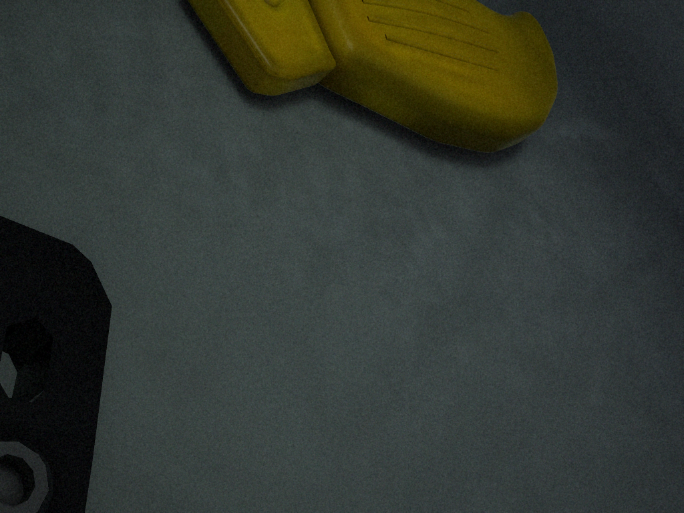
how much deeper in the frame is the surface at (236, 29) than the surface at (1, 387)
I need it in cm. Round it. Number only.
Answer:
11
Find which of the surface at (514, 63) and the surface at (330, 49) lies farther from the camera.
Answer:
surface at (514, 63)
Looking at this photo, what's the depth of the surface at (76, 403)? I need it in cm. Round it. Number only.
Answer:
13
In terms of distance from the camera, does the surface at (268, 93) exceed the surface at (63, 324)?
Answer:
yes
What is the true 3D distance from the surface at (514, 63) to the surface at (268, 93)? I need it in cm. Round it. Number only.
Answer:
8
